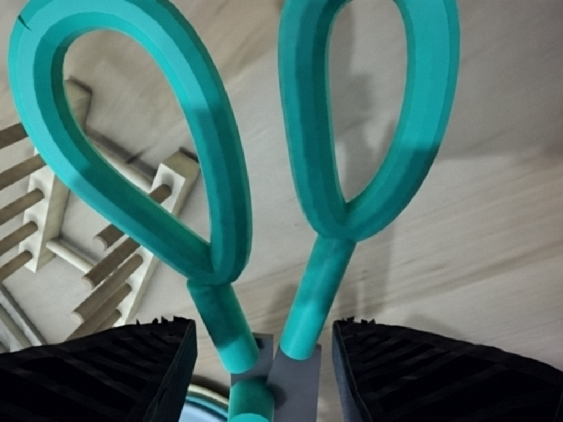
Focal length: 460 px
what is distance of the teal scissors at <306, 114> to the camera
Measure in centimetres. Leave out the unit. Answer: 8.7
I'm trying to tell which is farther from the camera, the wooden dish rack at <40, 214> or the point at <434, 416>. Answer: wooden dish rack at <40, 214>
For this photo, is the point at <325, 215> or the point at <7, 84> closer to the camera? Answer: point at <325, 215>
I'm checking: the point at <69, 186> further than 21 centimeters from the camera? Answer: no
which of the point at <474, 199> and the point at <93, 197> does the camera see from farther away Answer: point at <474, 199>
Range to the point at <183, 290> in centimetres? Leave out the unit. Answer: 28.0
